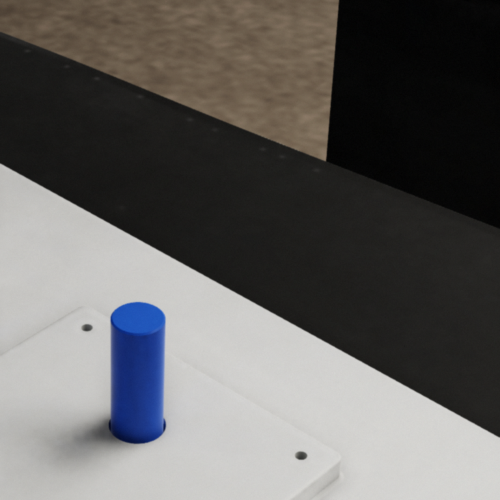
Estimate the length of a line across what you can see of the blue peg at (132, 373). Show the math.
Real size ~ 1.6 cm
Opposite edges: (110, 373), (164, 373)
Size in pixels = 164 - 110 = 54 px
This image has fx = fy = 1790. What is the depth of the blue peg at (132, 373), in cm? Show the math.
Depth = focal length * real size / size in pixels = 1790 * 1.6 / 54 = 53.0 cm
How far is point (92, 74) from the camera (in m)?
0.749
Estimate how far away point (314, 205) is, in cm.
67.5
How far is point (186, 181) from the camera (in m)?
0.685
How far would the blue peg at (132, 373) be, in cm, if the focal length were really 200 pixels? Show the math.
Depth = focal length * real size / size in pixels = 200 * 1.6 / 54 = 5.9 cm
